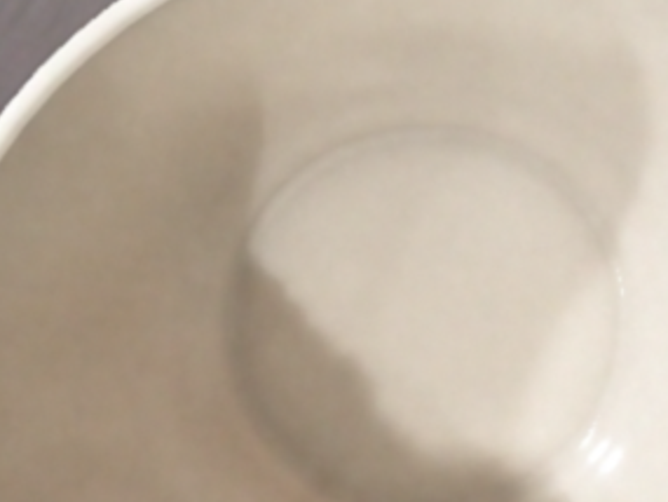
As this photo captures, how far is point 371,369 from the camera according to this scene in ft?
0.468

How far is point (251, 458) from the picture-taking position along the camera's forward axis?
0.469 ft

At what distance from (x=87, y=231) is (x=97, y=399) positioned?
20 mm

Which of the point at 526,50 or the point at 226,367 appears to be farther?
the point at 226,367

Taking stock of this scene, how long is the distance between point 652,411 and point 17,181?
0.259ft

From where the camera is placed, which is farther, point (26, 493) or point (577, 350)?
point (577, 350)

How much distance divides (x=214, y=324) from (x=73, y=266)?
25mm

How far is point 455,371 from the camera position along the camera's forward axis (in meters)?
0.142

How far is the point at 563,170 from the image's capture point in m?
0.135

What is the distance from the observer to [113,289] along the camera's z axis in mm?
128

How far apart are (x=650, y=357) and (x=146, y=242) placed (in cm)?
6.0

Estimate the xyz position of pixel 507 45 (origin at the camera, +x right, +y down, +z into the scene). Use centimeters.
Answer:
(1.8, -2.1, 12.2)

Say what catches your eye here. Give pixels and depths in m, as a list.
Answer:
- small cream bowl (514,409): 0.143 m

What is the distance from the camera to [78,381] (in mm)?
124

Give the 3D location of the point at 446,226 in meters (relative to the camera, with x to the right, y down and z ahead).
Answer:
(0.013, -0.003, 0.138)

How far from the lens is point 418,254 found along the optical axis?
13.9cm

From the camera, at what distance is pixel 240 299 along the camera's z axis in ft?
0.463
